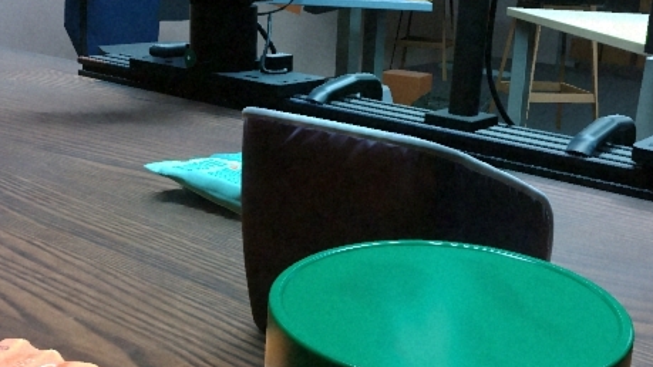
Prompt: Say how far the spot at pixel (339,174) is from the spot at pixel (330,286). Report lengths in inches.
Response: Just about 4.6 in.

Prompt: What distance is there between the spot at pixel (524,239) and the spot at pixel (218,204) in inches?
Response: Approximately 8.2 in.

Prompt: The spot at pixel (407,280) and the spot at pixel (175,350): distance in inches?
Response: approx 6.8 in

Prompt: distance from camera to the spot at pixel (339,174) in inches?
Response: It's roughly 10.9 in from the lens.

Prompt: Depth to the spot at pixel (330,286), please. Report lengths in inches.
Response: Somewhere near 6.4 in.

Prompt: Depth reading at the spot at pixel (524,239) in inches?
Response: Looks like 12.5 in.

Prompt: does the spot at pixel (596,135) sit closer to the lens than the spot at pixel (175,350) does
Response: Nope.

